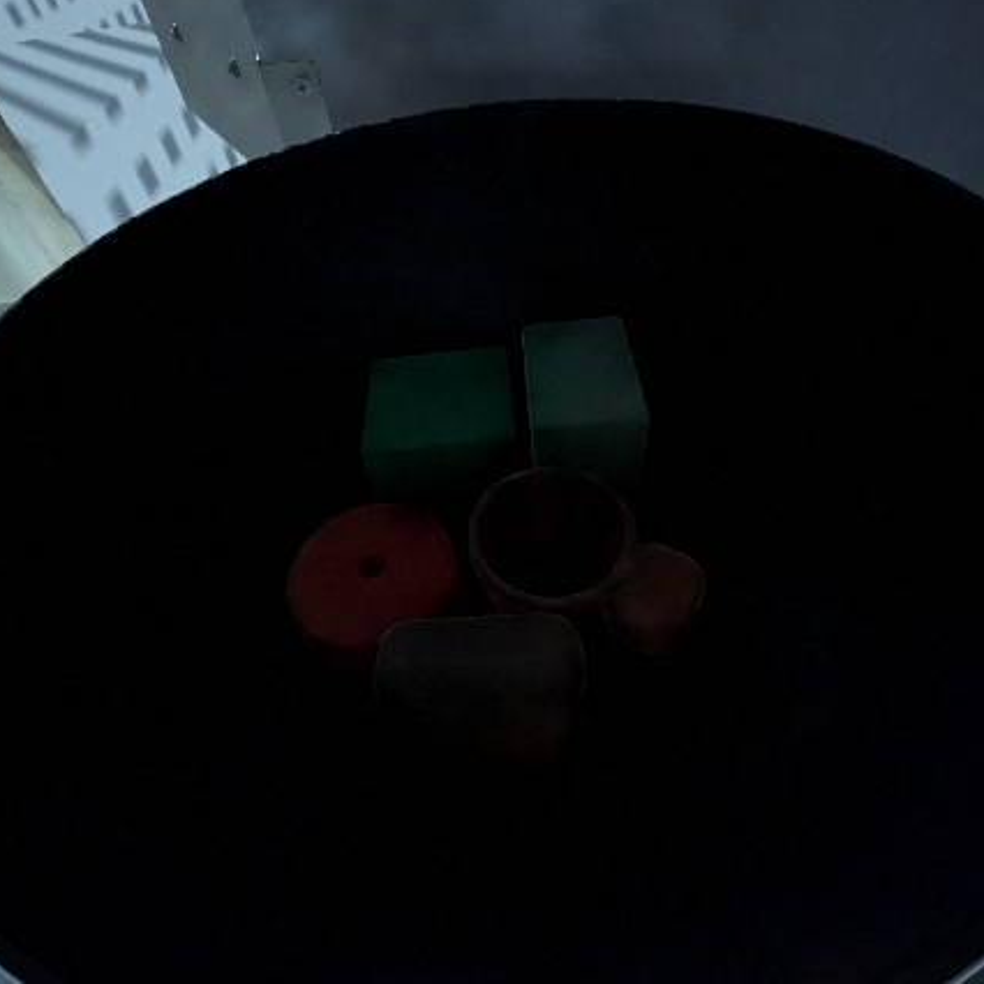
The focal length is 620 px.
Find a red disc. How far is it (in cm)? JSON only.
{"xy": [336, 592], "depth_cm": 12.2}
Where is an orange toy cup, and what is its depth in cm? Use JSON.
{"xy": [650, 587], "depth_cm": 10.3}
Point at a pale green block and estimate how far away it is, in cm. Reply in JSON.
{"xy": [590, 377], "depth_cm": 12.6}
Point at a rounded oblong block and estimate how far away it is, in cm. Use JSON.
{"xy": [518, 682], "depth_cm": 9.3}
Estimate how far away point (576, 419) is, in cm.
11.9
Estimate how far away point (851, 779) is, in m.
0.08
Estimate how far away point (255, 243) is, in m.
0.15
